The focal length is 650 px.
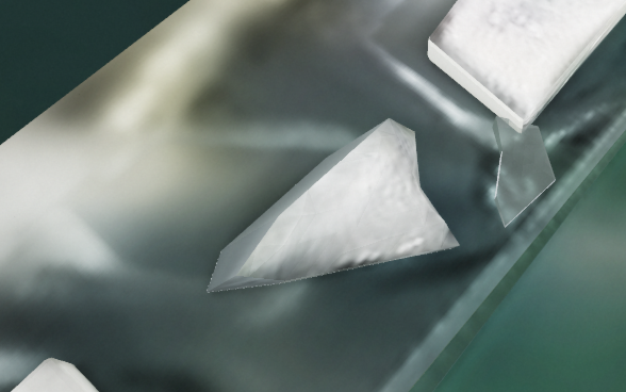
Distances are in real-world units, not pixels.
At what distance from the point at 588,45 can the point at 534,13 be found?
0.05 m

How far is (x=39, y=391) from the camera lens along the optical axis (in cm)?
44.3

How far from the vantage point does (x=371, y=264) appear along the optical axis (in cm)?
50.0

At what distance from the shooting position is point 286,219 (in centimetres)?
45.1

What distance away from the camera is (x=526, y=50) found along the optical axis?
53.8cm

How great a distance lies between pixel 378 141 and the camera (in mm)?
466

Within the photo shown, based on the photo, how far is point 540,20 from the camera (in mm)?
548

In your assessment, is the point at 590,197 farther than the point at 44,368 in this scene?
Yes

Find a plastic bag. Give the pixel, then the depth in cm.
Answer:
[375,188], 47.0 cm

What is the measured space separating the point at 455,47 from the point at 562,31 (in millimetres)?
93

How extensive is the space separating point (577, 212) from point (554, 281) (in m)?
0.06

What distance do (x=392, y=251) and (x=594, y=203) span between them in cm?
17.2

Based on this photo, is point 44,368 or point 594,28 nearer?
point 44,368

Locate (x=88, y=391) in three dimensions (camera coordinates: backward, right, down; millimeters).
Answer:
(-447, -147, 129)

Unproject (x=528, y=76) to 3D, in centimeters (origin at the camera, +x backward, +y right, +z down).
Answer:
(-52.8, 17.9, -9.9)

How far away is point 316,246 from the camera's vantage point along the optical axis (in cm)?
47.6

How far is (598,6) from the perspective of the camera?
0.55 meters
